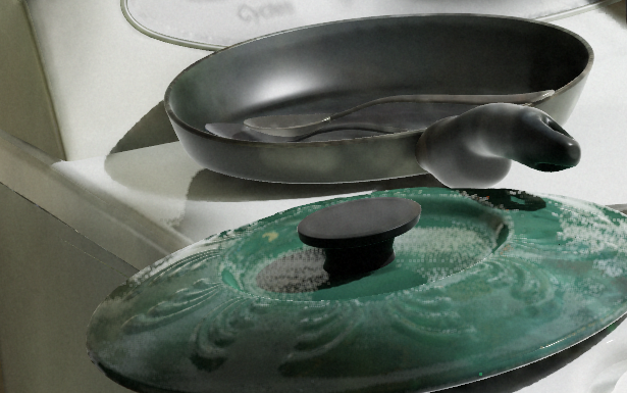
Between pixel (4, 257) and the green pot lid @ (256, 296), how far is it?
0.46 meters
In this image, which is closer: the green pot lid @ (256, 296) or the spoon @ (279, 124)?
the green pot lid
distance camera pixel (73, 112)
1.79 meters
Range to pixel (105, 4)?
1.81 meters
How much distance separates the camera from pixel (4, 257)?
1.88 meters
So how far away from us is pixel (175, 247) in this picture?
1.61 meters
